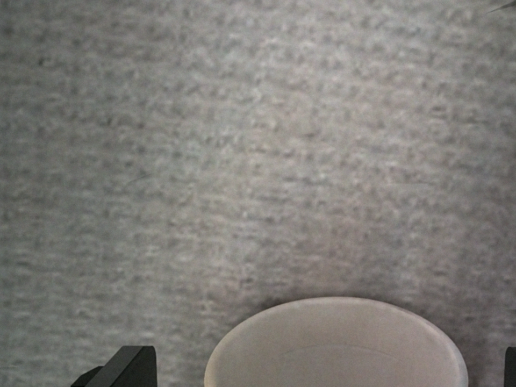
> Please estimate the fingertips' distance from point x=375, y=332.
The distance separating point x=375, y=332 from the fingertips is 5.4 centimeters.
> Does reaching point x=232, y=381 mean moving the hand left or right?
To center on point x=232, y=381, the arm must translate left.
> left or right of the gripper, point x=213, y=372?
With the gripper as reference, point x=213, y=372 sits to the left.
